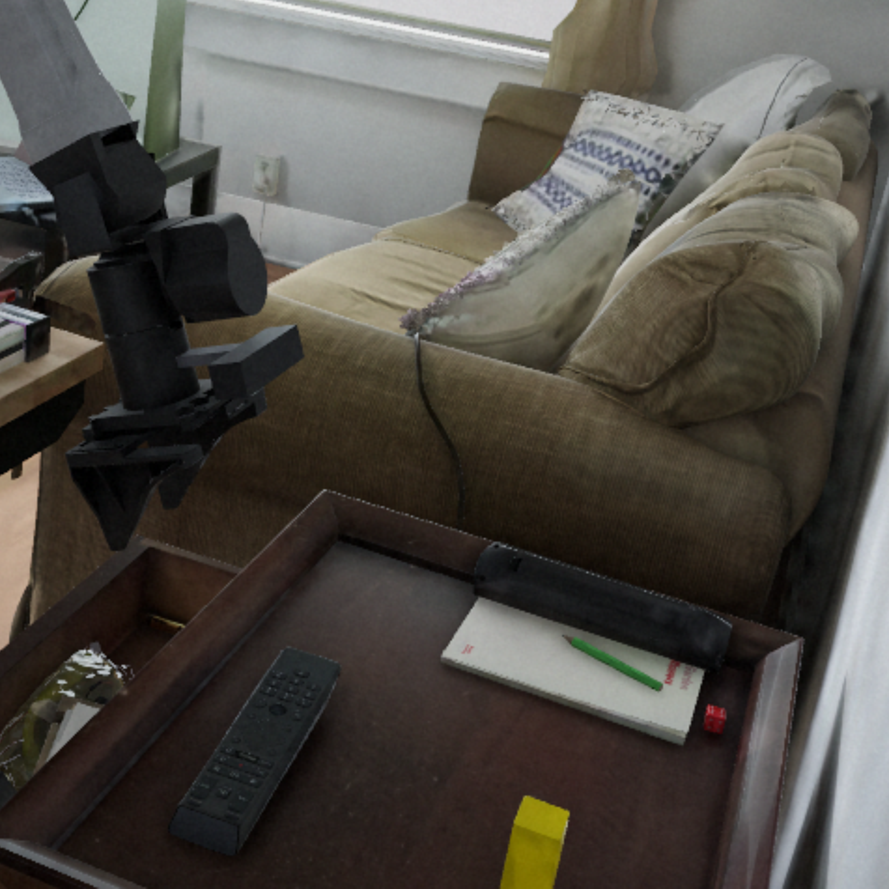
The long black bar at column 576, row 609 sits 1066 mm from the camera.
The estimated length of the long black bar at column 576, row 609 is 209 mm.
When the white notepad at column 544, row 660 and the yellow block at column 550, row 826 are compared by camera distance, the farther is the white notepad.
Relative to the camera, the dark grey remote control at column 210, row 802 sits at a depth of 809 mm.
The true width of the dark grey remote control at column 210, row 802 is 46 mm.
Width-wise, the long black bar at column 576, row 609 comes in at 48 mm.
